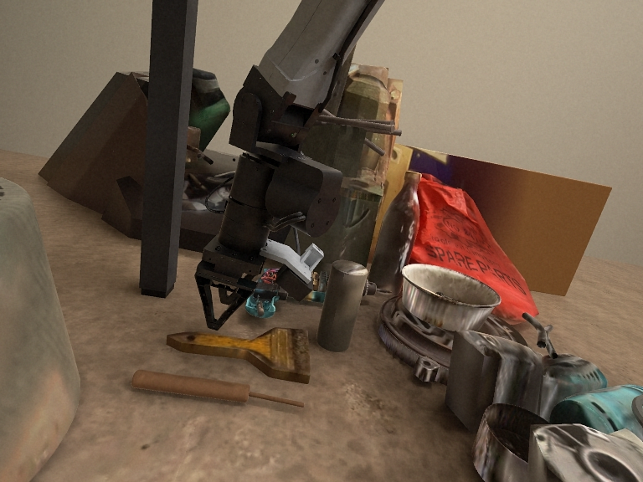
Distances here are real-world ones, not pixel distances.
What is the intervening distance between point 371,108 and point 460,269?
37.0cm

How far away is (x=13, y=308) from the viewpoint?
0.25 metres

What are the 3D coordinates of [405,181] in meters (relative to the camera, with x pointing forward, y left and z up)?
(0.701, -0.167, 0.119)

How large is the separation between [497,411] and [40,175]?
1.34 m

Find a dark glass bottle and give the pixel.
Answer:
[397,215]

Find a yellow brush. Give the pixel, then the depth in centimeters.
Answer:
[285,362], 44.5 centimeters

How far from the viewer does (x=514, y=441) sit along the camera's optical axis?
385 mm

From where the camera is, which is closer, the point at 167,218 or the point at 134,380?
the point at 134,380

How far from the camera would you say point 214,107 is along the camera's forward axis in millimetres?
819

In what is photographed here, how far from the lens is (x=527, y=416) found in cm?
39.0

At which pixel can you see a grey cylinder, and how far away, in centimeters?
[343,314], 49.2 centimeters

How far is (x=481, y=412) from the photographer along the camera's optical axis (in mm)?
404

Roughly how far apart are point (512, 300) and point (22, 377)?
0.75 meters

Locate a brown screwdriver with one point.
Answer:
(151,382)

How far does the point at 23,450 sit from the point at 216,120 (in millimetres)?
739

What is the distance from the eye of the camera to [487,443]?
35.0cm

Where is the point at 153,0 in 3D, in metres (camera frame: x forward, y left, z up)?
(0.440, 0.209, 0.299)

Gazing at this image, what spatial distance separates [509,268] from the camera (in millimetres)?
794

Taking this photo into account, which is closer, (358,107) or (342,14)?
(342,14)

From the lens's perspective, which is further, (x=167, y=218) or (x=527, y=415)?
(x=167, y=218)

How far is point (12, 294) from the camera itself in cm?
25.1
